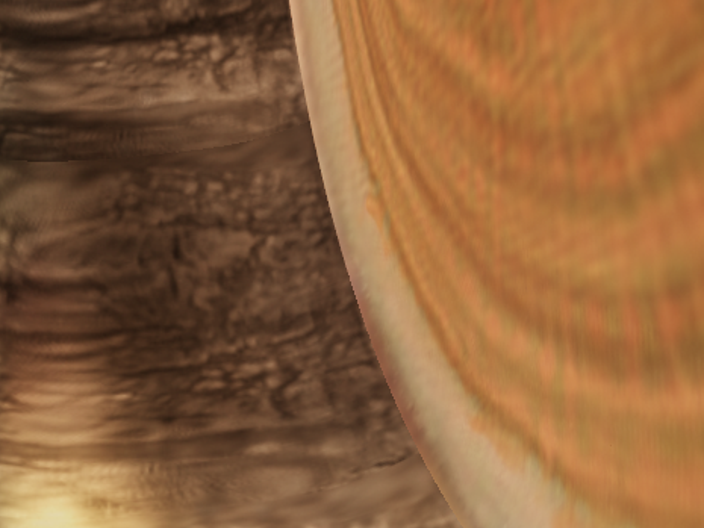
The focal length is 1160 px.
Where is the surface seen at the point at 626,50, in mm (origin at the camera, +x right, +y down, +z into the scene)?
(29, -22, 125)

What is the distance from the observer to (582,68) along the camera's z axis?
0.446ft

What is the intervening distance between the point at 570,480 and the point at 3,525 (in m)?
0.092

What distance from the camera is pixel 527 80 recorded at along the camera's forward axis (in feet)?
0.501

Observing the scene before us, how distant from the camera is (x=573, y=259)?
0.465 feet

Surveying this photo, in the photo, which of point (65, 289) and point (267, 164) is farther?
point (267, 164)

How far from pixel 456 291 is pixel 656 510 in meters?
0.069

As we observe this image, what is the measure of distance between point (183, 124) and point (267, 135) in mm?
21

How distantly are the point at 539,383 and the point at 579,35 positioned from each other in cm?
4.6

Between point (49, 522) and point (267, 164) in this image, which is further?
point (267, 164)

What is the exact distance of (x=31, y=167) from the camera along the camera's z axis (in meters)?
0.263

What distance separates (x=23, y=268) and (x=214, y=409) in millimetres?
59

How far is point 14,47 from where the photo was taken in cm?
27.8

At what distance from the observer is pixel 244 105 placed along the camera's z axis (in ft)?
0.895

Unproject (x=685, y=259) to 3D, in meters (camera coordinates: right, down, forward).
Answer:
(0.032, 0.000, 0.115)

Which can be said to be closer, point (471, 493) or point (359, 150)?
point (471, 493)

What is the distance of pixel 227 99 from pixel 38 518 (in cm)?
12.1

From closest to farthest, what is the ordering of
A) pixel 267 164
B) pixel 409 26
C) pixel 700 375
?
pixel 700 375, pixel 409 26, pixel 267 164

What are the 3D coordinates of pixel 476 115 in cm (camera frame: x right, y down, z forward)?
(1.8, -2.2, 17.4)

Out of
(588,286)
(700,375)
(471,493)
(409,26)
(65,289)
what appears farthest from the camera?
(65,289)

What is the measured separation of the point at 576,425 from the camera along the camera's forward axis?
0.469 ft

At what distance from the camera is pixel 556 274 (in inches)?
5.78

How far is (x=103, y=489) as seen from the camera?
0.639ft
